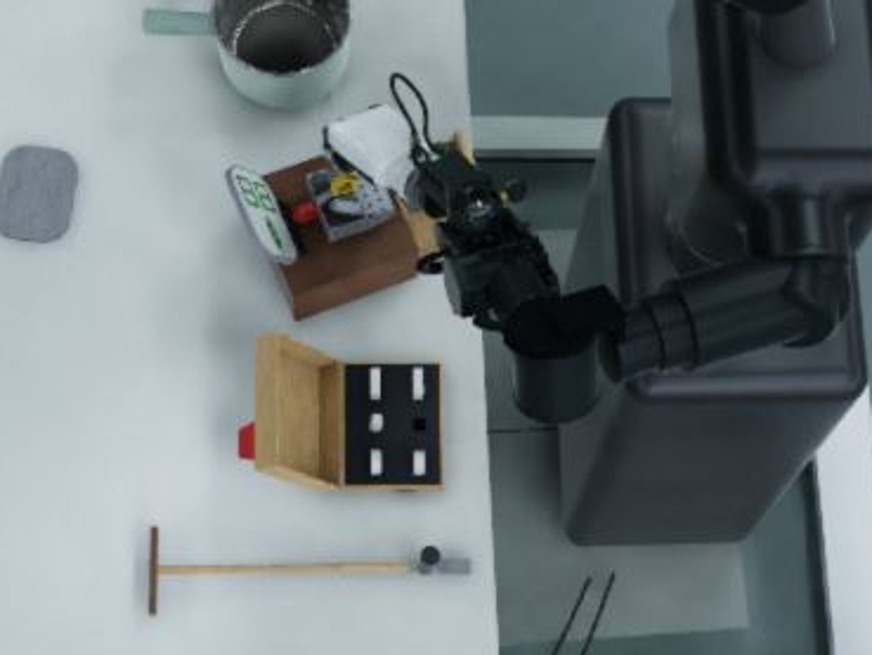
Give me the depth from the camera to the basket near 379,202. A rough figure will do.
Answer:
~7 ft
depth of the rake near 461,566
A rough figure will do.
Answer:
~7 ft
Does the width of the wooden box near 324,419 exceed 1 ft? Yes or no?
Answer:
No
